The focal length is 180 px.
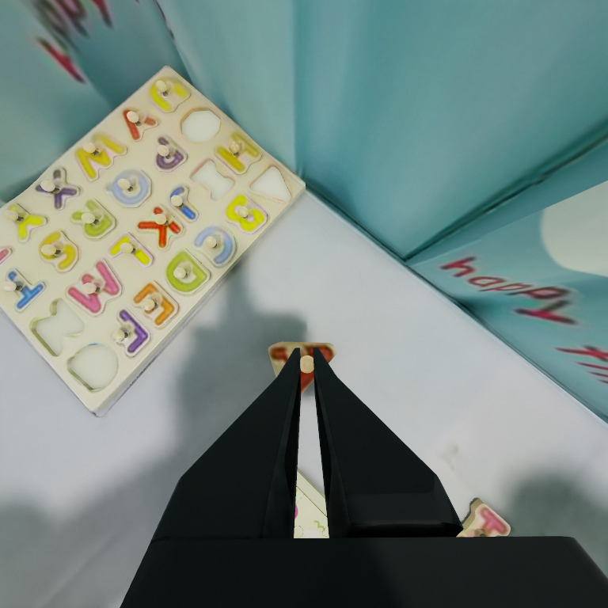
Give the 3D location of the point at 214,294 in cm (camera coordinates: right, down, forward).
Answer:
(-8.7, -0.9, 17.4)

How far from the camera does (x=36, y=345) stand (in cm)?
16.3

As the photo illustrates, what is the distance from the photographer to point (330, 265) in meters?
0.177

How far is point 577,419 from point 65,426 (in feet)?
1.508

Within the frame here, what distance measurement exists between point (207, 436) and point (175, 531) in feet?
0.545

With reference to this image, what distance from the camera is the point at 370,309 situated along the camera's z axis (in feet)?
0.562

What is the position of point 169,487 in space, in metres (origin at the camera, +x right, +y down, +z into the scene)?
(-0.117, 0.159, 0.154)

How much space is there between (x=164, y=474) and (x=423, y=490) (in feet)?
0.728

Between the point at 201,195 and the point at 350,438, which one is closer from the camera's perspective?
the point at 350,438

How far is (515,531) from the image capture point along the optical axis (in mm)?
149

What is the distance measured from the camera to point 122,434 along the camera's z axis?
160mm

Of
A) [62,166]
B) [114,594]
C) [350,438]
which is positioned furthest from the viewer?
[62,166]

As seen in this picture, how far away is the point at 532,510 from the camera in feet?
0.493

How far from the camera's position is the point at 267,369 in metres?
0.166

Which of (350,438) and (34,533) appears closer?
(350,438)

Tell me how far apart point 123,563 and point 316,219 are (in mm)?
345

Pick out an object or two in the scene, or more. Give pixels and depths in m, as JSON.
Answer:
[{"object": "wooden alphabet peg board", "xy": [46, 328], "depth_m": 0.168}]

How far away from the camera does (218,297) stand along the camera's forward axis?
0.570 feet
